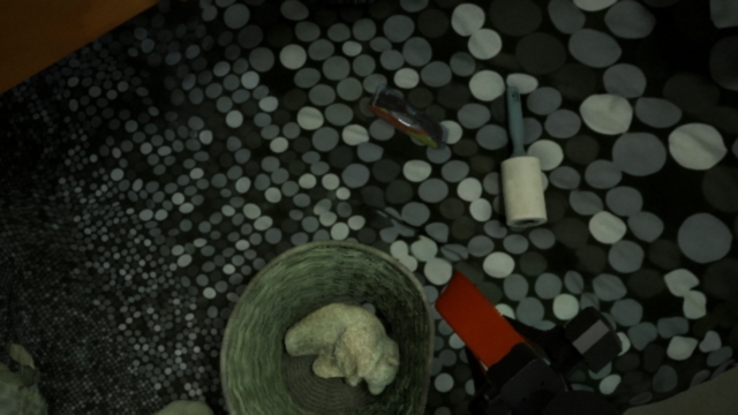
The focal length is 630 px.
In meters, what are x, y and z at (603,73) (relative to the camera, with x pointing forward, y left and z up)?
(1.053, -0.392, 0.225)

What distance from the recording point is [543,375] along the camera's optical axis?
0.523m

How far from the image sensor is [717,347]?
107.2 cm

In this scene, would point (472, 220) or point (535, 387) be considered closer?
point (535, 387)

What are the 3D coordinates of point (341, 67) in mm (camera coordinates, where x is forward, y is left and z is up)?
(1079, 46, 240)

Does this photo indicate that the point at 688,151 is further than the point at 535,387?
Yes

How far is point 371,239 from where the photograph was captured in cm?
102.5

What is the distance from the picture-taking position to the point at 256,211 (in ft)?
3.412

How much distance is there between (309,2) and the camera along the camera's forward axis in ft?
3.650

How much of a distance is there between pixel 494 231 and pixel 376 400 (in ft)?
1.066

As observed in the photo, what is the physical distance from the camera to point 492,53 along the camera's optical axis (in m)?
1.063

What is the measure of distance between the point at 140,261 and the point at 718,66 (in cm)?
99.6

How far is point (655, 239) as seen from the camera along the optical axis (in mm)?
994

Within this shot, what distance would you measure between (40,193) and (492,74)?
78.4 cm

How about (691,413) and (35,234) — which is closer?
(35,234)

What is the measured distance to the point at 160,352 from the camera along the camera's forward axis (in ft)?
3.331

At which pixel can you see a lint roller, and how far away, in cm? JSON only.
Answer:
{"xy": [529, 178], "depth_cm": 98.2}

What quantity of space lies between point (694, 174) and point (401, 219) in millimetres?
474

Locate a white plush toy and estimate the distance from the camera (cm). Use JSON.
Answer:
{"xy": [354, 352], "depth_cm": 89.5}
